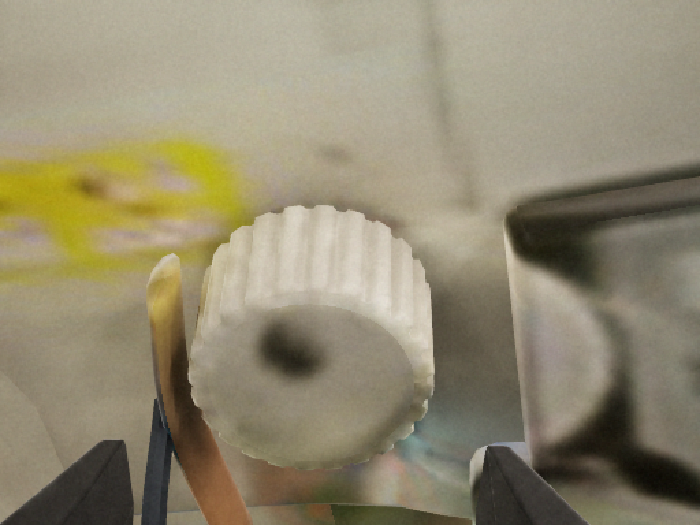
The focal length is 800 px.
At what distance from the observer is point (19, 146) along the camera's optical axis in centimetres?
13.5

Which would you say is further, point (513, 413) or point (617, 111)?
point (513, 413)

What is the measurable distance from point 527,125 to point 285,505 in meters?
0.102

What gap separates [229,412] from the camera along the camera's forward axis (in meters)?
0.130

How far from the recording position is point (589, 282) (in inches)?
5.25

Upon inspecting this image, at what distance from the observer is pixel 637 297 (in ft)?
0.443

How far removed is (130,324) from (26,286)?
0.020m

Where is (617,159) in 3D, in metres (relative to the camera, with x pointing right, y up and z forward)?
(0.045, 0.017, 0.134)

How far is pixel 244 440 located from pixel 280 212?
0.040 meters

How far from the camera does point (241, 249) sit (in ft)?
0.431

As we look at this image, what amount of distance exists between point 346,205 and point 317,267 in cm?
2.3

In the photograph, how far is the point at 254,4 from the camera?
12.4 cm

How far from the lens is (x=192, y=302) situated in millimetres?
152

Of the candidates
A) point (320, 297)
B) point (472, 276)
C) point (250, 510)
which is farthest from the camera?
point (250, 510)

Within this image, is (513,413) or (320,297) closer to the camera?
(320,297)

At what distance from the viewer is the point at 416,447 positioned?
17.1 centimetres

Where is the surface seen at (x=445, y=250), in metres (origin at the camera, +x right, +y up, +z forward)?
(0.017, 0.002, 0.144)
